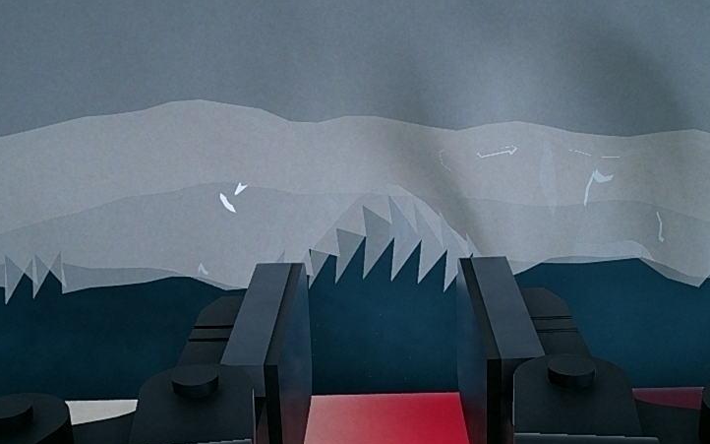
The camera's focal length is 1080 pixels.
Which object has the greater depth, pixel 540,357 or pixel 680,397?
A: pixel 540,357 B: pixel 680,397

B

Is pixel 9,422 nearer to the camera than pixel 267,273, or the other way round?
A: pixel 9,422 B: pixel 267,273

A

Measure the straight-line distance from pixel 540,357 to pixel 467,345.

2.6 cm

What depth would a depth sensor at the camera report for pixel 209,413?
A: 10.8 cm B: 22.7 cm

A

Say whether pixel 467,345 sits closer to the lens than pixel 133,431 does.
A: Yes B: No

B

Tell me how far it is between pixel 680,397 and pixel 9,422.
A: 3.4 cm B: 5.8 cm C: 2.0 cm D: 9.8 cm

D

